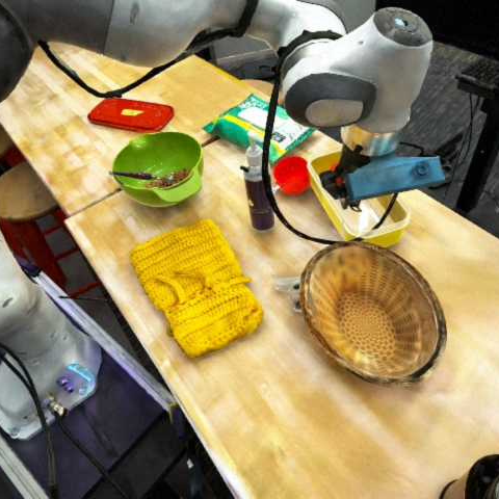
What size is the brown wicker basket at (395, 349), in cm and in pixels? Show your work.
Physical span ≈ 22.8 cm
Edge pixels: (314, 254), (433, 373)
Apparent span = sqrt((433 - 314)^2 + (373 - 254)^2) = 168 px
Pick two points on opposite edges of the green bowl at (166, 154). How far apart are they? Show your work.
Physical span ≈ 19.0 cm
Edge pixels: (112, 168), (203, 168)
Apparent span = 203 - 112 = 91 px
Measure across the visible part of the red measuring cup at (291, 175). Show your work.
Physical span ≈ 8.3 cm
Edge pixels: (291, 155), (291, 194)
Apparent span = 194 - 155 = 39 px
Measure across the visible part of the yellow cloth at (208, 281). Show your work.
Physical span ≈ 15.8 cm
Edge pixels: (158, 308), (239, 265)
Apparent span = sqrt((239 - 158)^2 + (308 - 265)^2) = 92 px
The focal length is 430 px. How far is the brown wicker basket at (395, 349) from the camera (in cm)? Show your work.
Depth = focal length * physical span / apparent span = 430 * 22.8 / 168 = 58.4 cm
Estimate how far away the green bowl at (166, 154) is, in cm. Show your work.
Depth = focal length * physical span / apparent span = 430 * 19.0 / 91 = 89.8 cm
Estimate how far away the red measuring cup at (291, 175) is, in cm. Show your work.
Depth = focal length * physical span / apparent span = 430 * 8.3 / 39 = 91.5 cm
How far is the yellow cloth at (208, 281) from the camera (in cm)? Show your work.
Depth = focal length * physical span / apparent span = 430 * 15.8 / 92 = 73.8 cm
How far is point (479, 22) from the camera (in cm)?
137.3
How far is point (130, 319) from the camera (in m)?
0.726
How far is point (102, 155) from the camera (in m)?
1.052
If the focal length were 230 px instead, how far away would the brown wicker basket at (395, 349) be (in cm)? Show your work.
Depth = focal length * physical span / apparent span = 230 * 22.8 / 168 = 31.2 cm
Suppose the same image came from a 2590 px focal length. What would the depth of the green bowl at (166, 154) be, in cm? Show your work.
Depth = focal length * physical span / apparent span = 2590 * 19.0 / 91 = 540.8 cm
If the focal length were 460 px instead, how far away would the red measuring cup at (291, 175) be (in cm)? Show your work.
Depth = focal length * physical span / apparent span = 460 * 8.3 / 39 = 97.9 cm
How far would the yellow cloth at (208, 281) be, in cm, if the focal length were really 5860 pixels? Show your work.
Depth = focal length * physical span / apparent span = 5860 * 15.8 / 92 = 1006.4 cm
